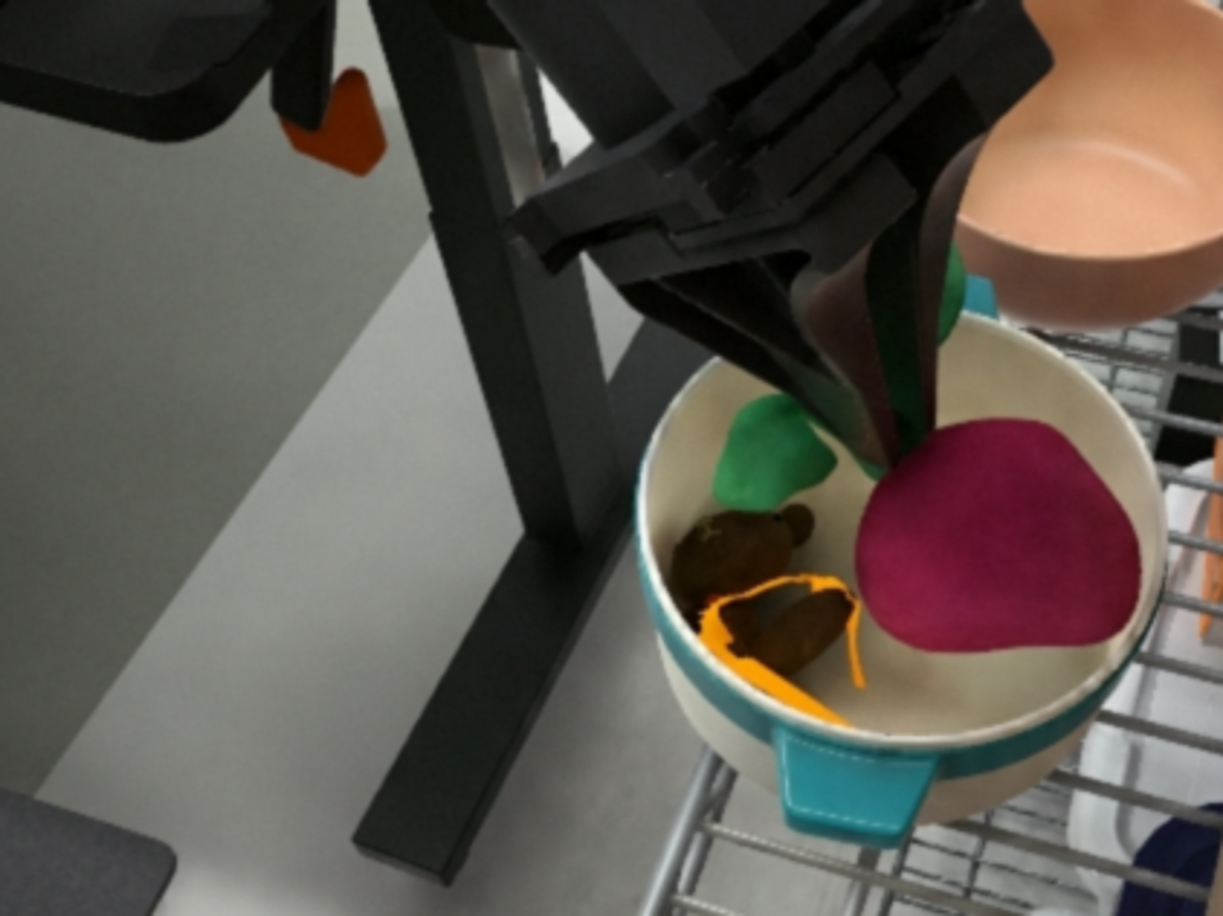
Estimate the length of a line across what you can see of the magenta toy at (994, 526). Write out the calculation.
Real span ≈ 6.1 cm
Edge pixels: (858, 535), (1129, 519)
Span in pixels = √((1129 - 858)² + (535 - 519)²) = 271 px
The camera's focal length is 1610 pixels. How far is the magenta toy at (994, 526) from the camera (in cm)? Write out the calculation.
Depth = focal length · real span / span in pixels = 1610 · 6.1 / 271 = 36.2 cm
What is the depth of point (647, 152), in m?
0.27
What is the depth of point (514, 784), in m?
1.22
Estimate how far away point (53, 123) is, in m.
1.69
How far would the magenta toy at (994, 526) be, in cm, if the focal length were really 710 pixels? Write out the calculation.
Depth = focal length · real span / span in pixels = 710 · 6.1 / 271 = 16.0 cm
